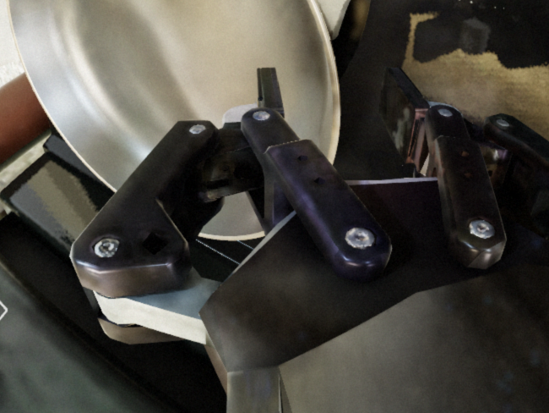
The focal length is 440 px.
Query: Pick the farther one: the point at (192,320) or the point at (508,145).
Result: the point at (508,145)
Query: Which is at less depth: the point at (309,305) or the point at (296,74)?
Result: the point at (309,305)
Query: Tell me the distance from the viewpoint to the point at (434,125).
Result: 118 millimeters
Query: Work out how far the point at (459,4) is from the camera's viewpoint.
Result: 152 millimeters
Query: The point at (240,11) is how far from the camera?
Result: 186 millimeters
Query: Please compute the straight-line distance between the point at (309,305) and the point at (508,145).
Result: 84 millimeters
